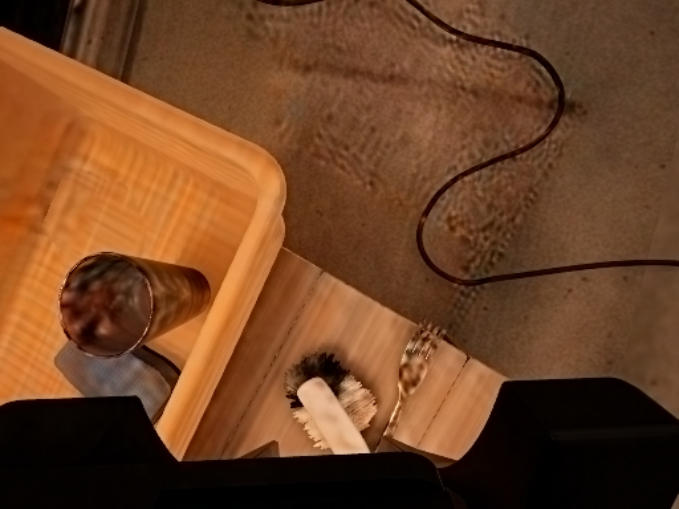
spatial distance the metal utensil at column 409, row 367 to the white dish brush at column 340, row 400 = 3 inches
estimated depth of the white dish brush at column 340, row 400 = 11 inches
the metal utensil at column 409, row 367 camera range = 11 inches
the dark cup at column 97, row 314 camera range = 10 inches
